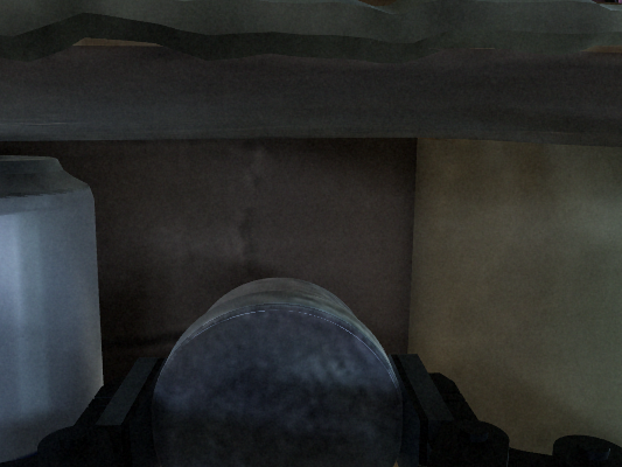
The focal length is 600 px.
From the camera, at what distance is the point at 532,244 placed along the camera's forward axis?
0.150 meters

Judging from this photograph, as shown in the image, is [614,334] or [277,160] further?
[277,160]

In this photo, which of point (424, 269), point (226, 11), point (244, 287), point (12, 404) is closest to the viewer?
point (226, 11)

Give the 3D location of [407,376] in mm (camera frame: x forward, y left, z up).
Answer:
(134, -22, -32)

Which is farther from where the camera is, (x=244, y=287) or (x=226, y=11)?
(x=244, y=287)

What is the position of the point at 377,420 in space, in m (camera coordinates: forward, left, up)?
(0.131, -0.015, -0.041)

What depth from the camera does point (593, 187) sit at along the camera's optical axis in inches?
5.08

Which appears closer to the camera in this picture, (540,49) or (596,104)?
(540,49)

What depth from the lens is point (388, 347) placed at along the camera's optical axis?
0.680 ft

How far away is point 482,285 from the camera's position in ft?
0.554

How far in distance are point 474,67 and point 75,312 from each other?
113 millimetres

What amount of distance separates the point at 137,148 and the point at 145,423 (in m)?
0.085

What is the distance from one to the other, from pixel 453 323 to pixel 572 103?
12.2 centimetres

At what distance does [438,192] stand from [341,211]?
3.1 cm

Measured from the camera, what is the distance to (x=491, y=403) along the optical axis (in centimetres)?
16.3

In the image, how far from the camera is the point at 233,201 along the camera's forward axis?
0.610ft

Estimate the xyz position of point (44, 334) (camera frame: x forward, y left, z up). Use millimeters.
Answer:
(124, 56, -21)

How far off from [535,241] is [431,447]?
0.204 ft

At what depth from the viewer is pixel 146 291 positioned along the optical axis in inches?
7.20

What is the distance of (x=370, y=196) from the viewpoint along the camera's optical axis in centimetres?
19.8

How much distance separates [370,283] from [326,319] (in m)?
0.077

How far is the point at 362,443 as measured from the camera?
13.2 centimetres

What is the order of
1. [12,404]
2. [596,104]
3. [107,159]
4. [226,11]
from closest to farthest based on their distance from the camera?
[226,11] → [596,104] → [12,404] → [107,159]
